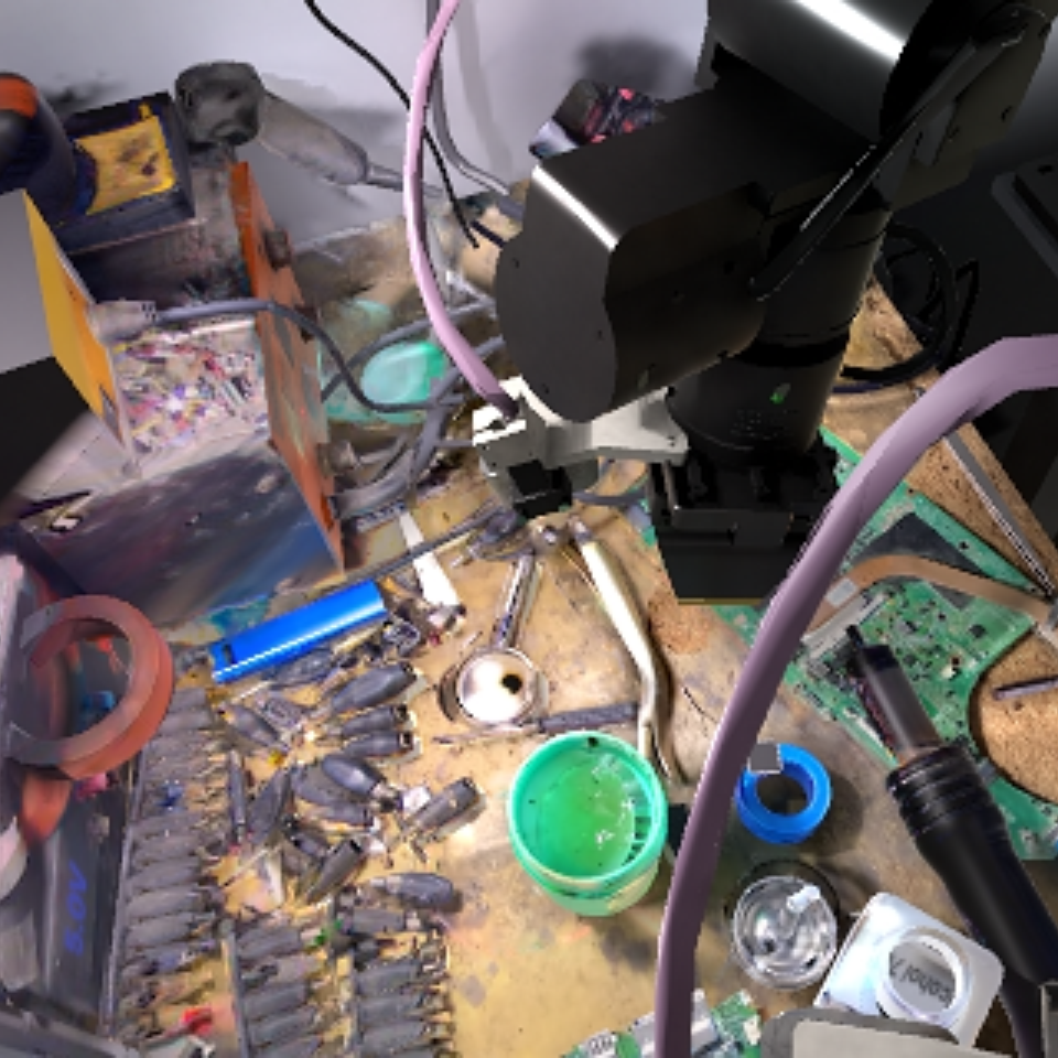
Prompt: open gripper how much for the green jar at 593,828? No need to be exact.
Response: 7 centimeters

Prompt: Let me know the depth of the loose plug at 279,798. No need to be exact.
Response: 50 centimeters

